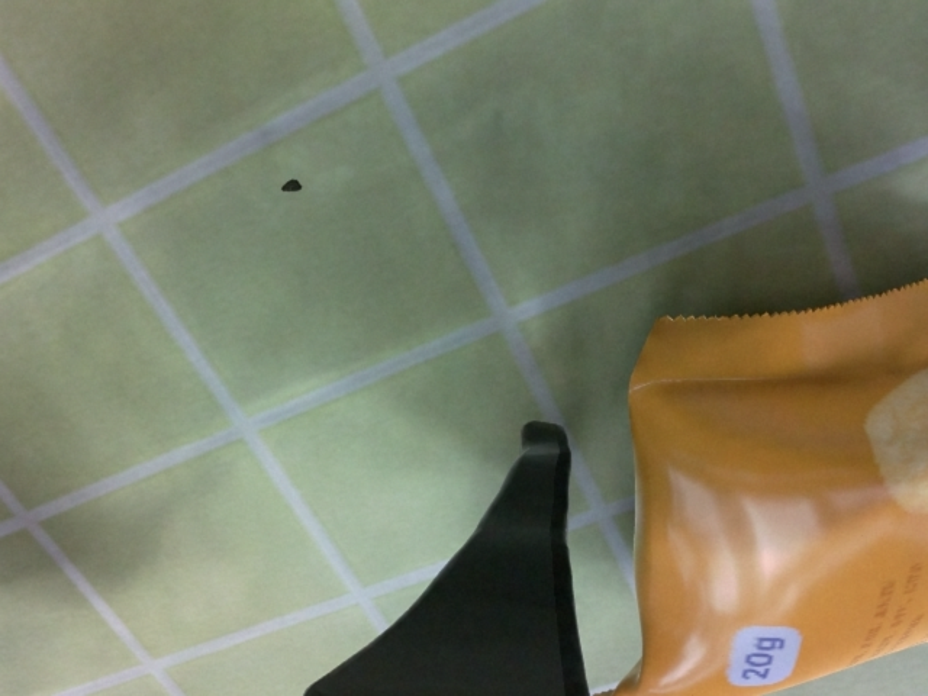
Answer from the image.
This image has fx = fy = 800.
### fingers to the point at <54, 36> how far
Around 0.126 m.

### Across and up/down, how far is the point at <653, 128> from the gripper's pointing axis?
0.030 m left, then 0.049 m up.

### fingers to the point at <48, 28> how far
Around 0.127 m.

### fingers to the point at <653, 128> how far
Around 0.058 m.

